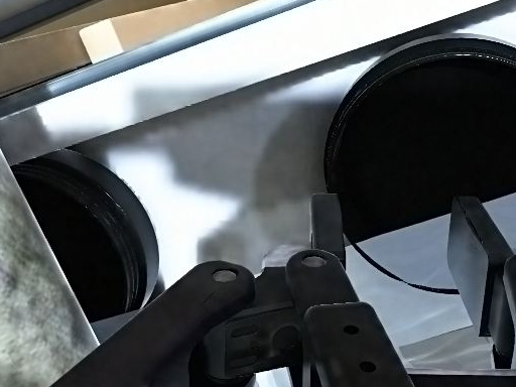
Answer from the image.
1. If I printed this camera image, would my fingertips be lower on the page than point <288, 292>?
no
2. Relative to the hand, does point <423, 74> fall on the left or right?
right
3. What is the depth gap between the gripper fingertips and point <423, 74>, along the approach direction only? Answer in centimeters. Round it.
7
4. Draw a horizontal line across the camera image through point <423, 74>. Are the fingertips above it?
no
